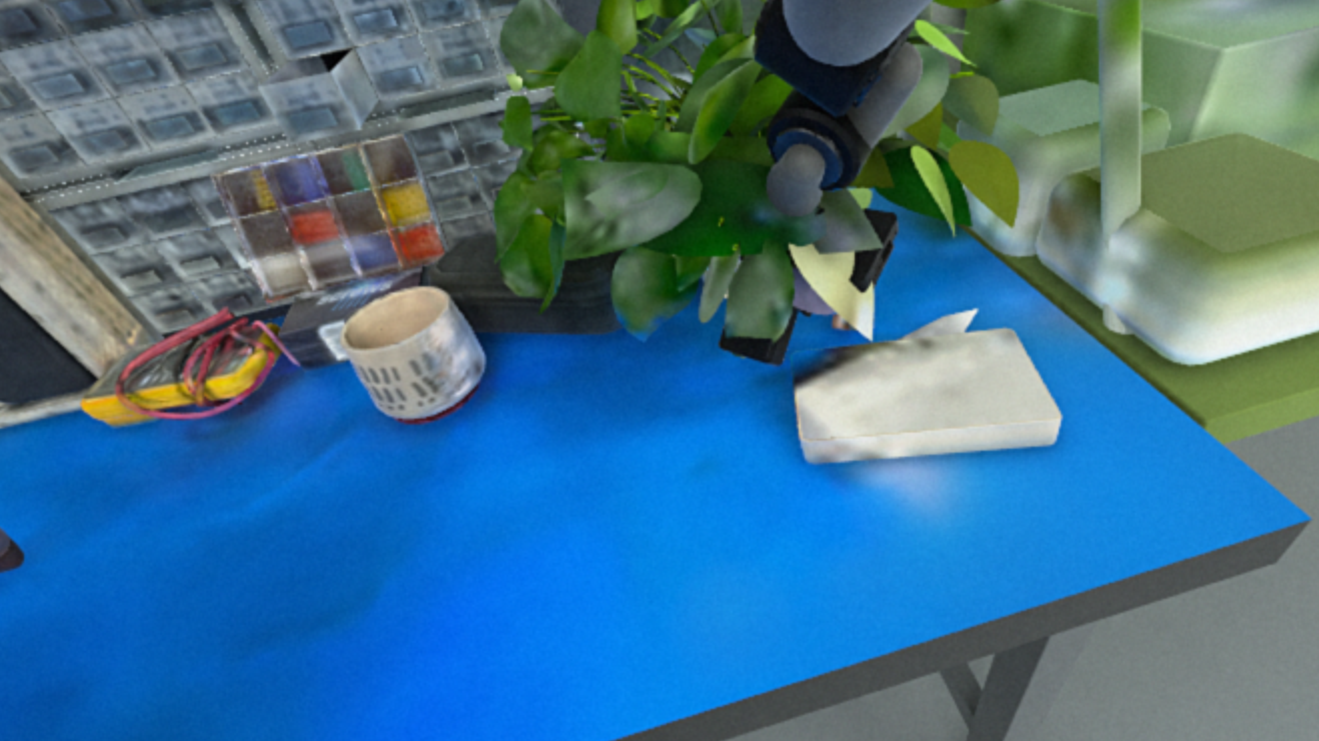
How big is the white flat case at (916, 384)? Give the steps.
Actual size ≈ 18.1 cm
Opposite edges: (795, 394), (1038, 375)
Size in pixels = √((1038 − 795)² + (394 − 375)²) = 244 px
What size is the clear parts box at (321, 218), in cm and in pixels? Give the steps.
Actual size ≈ 19.6 cm
Opposite edges: (238, 238), (429, 193)
Size in pixels = √((429 − 238)² + (238 − 193)²) = 196 px
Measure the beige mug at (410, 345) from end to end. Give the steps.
Actual size ≈ 12.2 cm
Opposite edges: (383, 296), (446, 409)
Size in pixels = √((446 − 383)² + (409 − 296)²) = 129 px
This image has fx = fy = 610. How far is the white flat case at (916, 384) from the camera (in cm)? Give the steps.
Depth = focal length × actual size ÷ size in pixels = 610 × 18.1 ÷ 244 = 45.2 cm
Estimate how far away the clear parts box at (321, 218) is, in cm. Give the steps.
Depth = focal length × actual size ÷ size in pixels = 610 × 19.6 ÷ 196 = 61.0 cm
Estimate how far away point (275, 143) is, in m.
0.62
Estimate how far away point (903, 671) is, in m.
0.37
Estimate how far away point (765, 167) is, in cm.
38.3
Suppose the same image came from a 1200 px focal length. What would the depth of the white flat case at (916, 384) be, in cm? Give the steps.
Depth = focal length × actual size ÷ size in pixels = 1200 × 18.1 ÷ 244 = 89.0 cm
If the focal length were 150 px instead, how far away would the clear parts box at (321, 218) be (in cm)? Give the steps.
Depth = focal length × actual size ÷ size in pixels = 150 × 19.6 ÷ 196 = 15.0 cm
